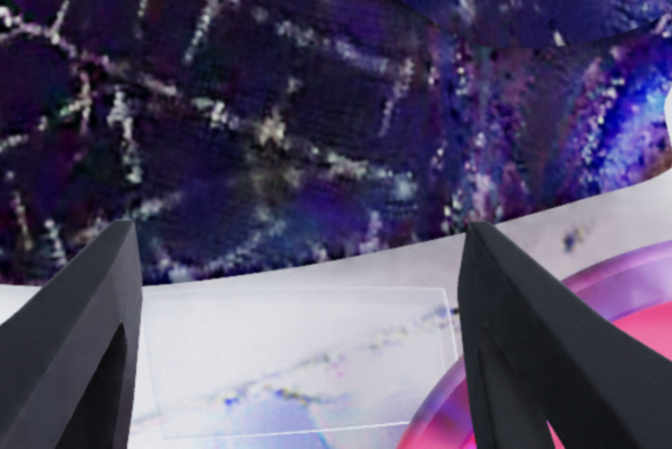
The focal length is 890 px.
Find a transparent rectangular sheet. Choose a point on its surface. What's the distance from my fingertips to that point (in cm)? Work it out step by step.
Where the fingertips would meet: at (300, 253), depth ≈ 12.8 cm
Transparent rectangular sheet: at (248, 358), depth ≈ 24.7 cm
Forward = object depth − fingertip depth = 24.7 − 12.8 = 11.9 cm
Right of the fingertips ≈ -1.2 cm
Down from the fingertips ≈ 3.9 cm
Total distance = √(forward² + right² + down²) = √(11.9² + (-1.2)² + 3.9²) = 12.6 cm
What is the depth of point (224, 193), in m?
0.24
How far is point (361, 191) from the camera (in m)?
0.23
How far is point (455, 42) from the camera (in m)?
0.23
